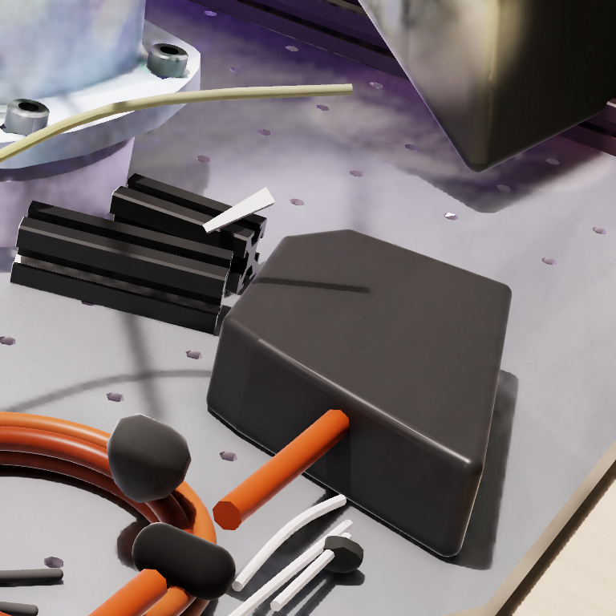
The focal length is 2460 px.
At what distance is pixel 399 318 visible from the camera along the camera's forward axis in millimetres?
714

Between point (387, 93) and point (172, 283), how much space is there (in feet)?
0.78

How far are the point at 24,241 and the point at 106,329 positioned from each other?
37mm

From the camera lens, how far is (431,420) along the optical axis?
0.66 m

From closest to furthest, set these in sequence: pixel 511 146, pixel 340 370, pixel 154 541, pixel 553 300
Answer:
pixel 154 541
pixel 340 370
pixel 553 300
pixel 511 146

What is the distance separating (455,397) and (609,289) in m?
0.17

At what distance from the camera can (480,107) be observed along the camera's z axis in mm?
854

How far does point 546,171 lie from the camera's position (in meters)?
0.92

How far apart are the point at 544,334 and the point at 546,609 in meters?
0.14

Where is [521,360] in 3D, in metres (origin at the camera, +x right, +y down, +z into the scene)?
(0.067, 0.017, 0.776)

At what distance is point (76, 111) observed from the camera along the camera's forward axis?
76.7 centimetres

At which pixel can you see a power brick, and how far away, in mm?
(407, 354), 695 mm

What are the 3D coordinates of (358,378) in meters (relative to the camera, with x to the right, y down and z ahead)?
(0.014, 0.019, 0.676)

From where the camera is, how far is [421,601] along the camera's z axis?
0.64m

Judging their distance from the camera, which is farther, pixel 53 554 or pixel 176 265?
pixel 176 265

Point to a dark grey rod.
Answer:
[55,575]

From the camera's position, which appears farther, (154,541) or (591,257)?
(591,257)

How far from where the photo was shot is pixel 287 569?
0.62 meters

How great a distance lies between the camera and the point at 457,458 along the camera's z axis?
0.65 metres
